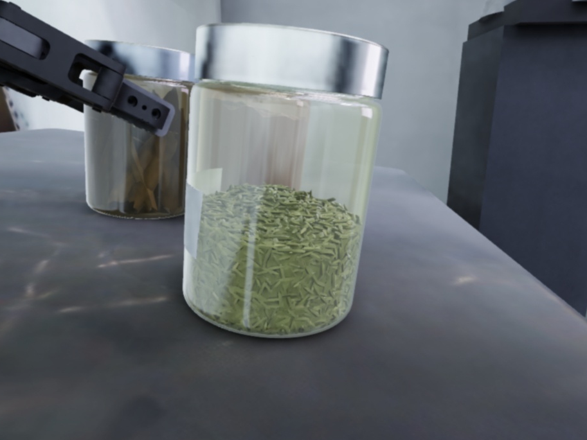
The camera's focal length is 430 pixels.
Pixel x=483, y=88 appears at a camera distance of 50 cm.
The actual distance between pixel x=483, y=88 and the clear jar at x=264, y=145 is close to 44 cm.
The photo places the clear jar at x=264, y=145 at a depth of 15 cm.
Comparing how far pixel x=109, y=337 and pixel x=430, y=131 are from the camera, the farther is pixel x=430, y=131.
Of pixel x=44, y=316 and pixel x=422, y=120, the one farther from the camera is pixel x=422, y=120.
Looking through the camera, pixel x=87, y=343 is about 15 cm away.
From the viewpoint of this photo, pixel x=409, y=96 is 204 cm away.
